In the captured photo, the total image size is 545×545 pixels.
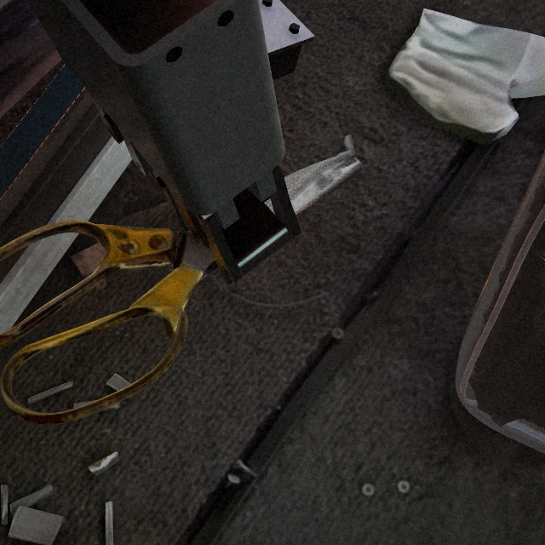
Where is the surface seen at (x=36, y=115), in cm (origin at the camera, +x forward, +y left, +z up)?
(54.6, 12.3, 8.2)

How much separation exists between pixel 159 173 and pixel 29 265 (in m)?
0.229

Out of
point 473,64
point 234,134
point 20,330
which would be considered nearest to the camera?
point 234,134

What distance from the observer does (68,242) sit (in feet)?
1.953

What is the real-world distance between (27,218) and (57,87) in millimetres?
72

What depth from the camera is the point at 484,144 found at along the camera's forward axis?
2.165 ft

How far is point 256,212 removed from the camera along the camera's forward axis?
1.340 ft

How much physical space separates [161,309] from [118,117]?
0.122 m

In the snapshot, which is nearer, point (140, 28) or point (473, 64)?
point (140, 28)

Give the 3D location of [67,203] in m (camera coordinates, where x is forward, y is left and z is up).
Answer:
(0.575, 0.112, 0.038)

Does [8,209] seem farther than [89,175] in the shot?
No

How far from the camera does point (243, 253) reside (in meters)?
0.402

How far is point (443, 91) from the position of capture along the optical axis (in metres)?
0.666

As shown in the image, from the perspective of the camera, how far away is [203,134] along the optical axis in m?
0.310

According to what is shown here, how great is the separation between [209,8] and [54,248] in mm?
331

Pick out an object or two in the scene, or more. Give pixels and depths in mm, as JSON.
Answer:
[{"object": "white rag", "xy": [455, 69], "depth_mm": 676}, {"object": "yellow handled scissors", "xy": [119, 258], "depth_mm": 461}]

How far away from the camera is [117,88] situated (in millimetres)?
299

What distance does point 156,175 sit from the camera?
1.452 feet
